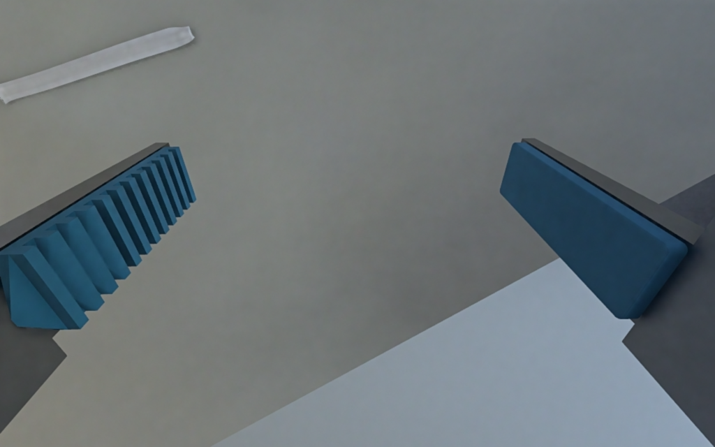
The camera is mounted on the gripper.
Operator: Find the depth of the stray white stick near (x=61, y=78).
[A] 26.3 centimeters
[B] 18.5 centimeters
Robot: [B] 18.5 centimeters
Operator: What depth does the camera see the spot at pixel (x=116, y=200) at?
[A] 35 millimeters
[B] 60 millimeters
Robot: [B] 60 millimeters
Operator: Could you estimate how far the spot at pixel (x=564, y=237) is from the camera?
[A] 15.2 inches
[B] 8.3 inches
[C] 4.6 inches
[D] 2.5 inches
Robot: [D] 2.5 inches
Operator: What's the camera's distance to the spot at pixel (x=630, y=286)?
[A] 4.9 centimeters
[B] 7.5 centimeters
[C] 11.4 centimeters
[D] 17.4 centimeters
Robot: [A] 4.9 centimeters
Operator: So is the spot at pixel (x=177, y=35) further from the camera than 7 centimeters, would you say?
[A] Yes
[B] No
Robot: [A] Yes
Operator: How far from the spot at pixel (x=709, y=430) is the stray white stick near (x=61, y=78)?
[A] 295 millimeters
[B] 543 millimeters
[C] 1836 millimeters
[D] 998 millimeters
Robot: [A] 295 millimeters
